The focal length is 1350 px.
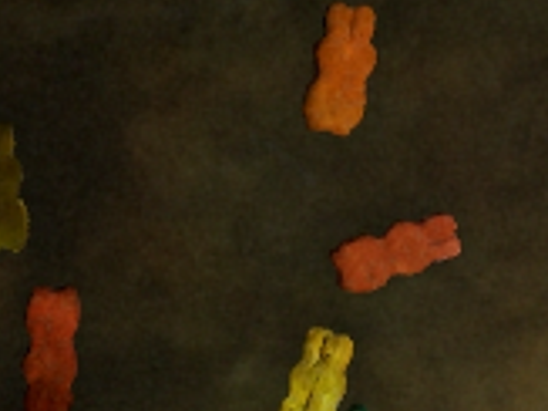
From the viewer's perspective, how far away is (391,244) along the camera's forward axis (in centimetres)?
30.7

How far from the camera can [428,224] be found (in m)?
0.31

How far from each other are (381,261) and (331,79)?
0.04 metres

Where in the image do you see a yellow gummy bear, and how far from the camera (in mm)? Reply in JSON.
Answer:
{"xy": [1, 176], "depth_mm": 300}

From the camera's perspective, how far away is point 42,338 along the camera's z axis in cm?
30.2

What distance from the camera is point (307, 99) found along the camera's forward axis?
0.31 m

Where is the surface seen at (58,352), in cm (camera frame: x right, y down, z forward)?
(-4.9, 3.3, 30.2)

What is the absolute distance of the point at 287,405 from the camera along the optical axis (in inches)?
12.10

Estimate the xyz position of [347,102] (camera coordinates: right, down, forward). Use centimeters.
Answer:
(1.6, -2.3, 30.6)

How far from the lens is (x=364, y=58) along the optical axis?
30.6 cm

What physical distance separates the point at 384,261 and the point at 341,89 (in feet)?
0.13

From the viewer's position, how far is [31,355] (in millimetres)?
302

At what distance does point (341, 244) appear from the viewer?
30.7 cm

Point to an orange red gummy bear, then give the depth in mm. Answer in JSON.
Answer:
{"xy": [45, 385], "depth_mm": 302}
